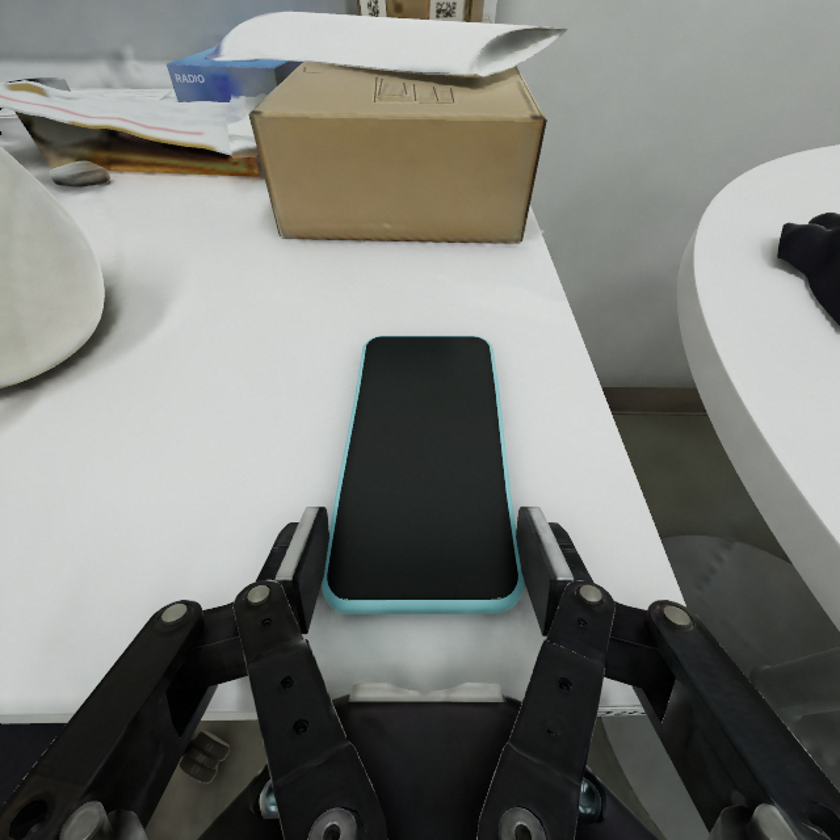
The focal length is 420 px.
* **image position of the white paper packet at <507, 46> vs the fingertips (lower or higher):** Higher
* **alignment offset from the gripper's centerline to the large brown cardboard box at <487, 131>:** Right 1.6 inches; up 6.3 inches
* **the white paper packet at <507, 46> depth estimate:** 13.7 inches
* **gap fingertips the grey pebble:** 17.6 inches
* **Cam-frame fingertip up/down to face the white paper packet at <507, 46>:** Up
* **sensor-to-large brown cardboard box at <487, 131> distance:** 10.2 inches
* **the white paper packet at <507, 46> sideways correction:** Right 2.8 inches
